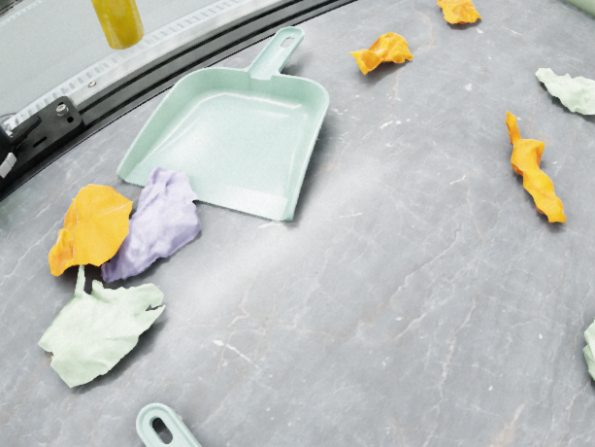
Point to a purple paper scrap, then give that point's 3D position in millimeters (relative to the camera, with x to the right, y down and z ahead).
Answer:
(160, 213), at (-91, -7, 270)

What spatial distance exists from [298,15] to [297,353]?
0.378 metres

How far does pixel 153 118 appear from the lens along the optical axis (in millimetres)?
319

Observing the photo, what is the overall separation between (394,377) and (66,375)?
189 mm

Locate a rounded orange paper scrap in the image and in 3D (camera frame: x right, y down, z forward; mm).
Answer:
[85, 243], at (-138, 12, 252)

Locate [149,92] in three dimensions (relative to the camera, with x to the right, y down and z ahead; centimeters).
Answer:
(-13.8, -12.3, 36.8)

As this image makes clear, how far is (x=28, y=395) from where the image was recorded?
0.702 feet

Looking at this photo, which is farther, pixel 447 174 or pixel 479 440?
pixel 447 174

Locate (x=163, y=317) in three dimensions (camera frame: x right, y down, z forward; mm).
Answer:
(-81, 56, 241)

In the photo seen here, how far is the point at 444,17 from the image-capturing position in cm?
41.1

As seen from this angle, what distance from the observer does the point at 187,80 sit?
34.1cm

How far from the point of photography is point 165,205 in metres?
0.274

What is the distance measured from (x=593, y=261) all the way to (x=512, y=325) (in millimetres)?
85

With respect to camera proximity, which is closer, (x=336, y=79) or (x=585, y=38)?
(x=336, y=79)

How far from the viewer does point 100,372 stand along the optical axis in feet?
0.706

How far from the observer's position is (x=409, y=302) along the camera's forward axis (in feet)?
0.774

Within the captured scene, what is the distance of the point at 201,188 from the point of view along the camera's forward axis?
0.292 meters

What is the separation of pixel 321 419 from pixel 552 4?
590 millimetres

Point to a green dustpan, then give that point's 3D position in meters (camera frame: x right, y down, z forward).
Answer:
(259, 108), at (-0.031, -0.095, 0.340)

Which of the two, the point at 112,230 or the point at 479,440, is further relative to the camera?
the point at 112,230
